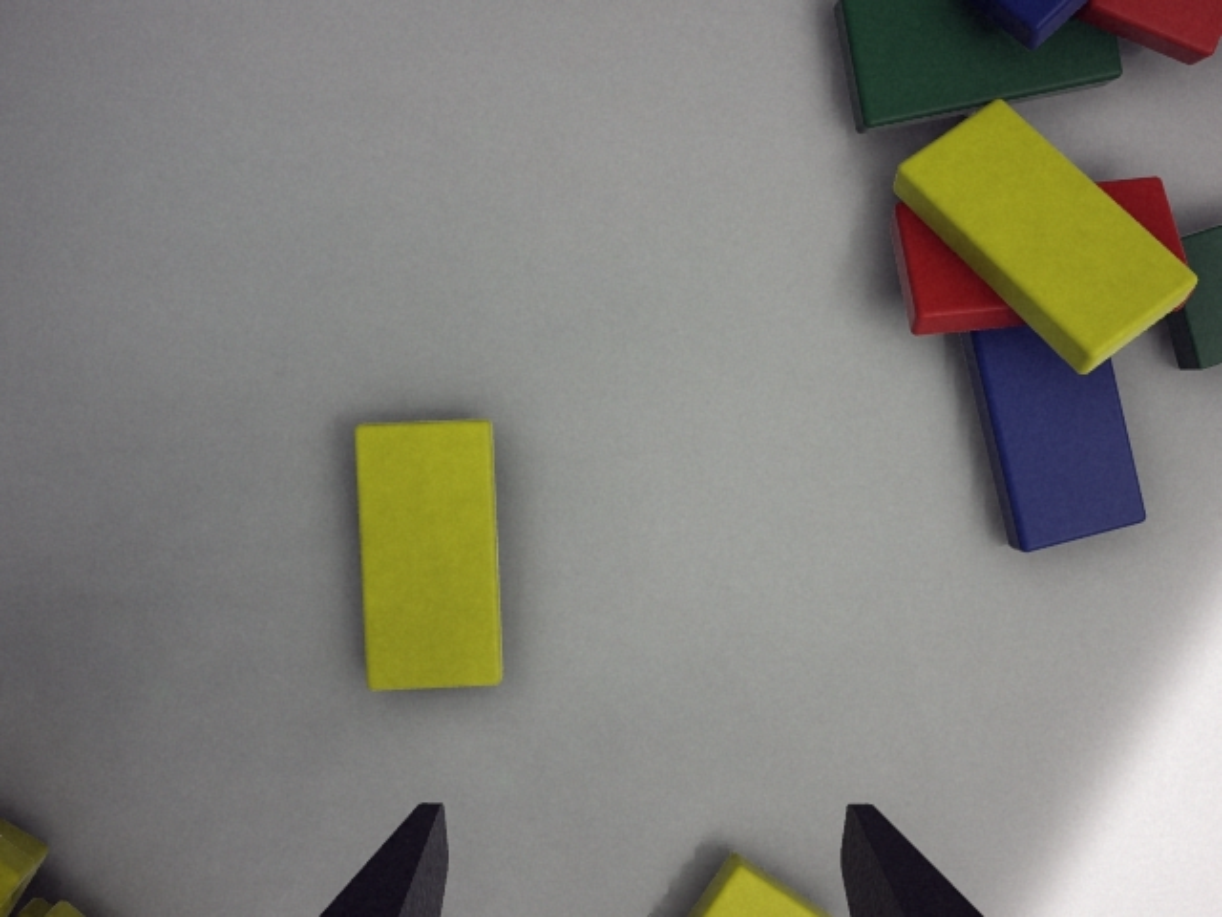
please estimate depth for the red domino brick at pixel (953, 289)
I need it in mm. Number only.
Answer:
188
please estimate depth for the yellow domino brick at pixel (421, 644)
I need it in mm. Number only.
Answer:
194
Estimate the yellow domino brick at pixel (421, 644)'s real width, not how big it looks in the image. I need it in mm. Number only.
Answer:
21
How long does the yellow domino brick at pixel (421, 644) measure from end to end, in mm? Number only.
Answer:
42
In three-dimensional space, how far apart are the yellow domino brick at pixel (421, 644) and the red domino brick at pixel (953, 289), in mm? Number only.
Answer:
99
